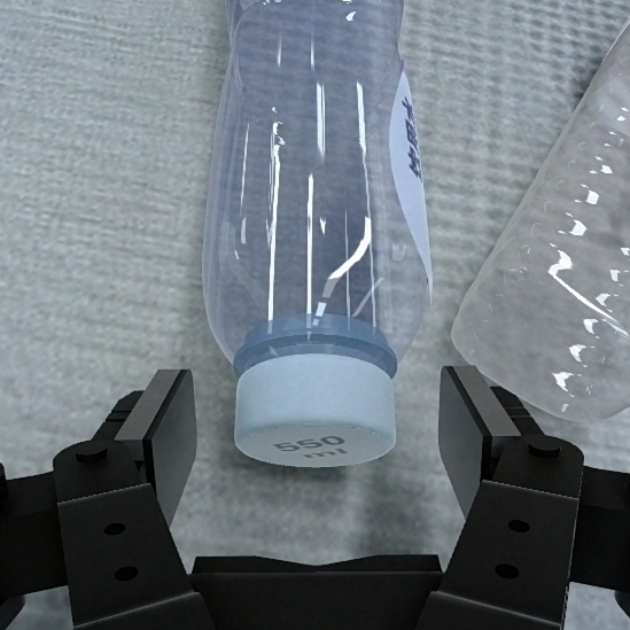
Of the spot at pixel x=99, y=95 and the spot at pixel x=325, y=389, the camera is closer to the spot at pixel x=325, y=389.
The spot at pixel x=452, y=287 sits 21 cm from the camera.
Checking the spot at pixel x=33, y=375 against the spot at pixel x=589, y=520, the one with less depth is the spot at pixel x=589, y=520.
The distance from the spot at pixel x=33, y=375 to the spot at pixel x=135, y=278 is 4 cm.
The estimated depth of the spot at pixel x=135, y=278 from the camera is 20 cm.
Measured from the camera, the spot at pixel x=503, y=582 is 7 cm away.
